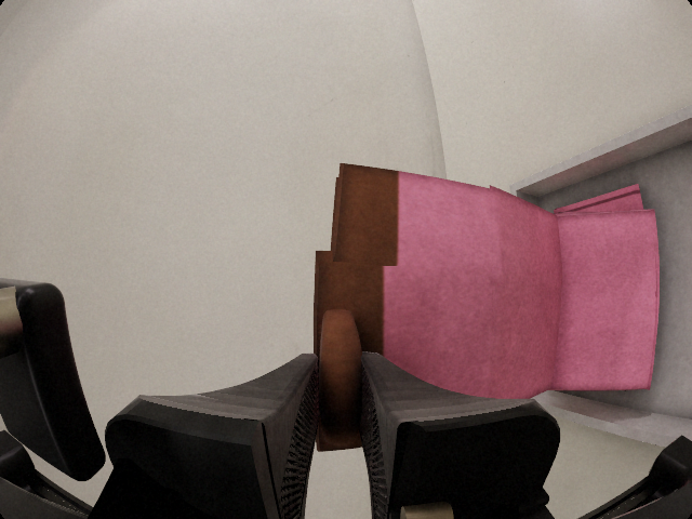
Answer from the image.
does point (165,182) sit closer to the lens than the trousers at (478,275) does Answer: no
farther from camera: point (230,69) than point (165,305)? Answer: yes
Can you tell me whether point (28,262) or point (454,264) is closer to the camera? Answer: point (454,264)
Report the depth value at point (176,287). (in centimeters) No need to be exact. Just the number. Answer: 32
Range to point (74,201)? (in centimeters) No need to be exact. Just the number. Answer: 28
